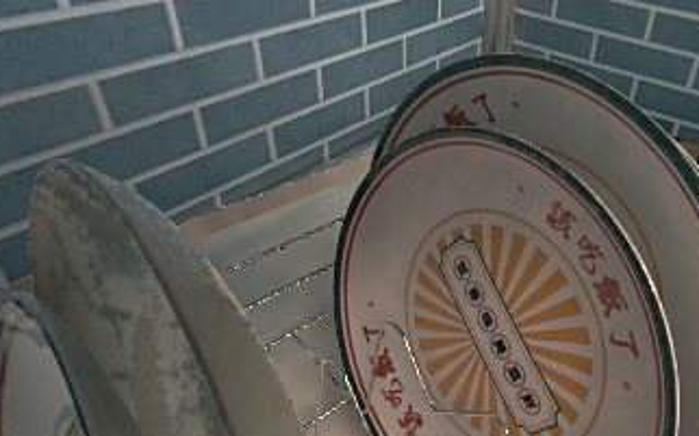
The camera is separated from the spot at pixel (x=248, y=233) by 45.9 centimetres.
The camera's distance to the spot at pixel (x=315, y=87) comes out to 52.5 centimetres.
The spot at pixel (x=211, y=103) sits 45.8 centimetres from the camera.
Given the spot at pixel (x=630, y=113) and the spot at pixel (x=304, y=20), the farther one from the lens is the spot at pixel (x=304, y=20).
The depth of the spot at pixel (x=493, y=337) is 21.9 centimetres.
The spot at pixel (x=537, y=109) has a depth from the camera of 19.5 centimetres.
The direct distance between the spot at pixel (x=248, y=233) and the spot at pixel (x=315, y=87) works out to 16.0 centimetres.
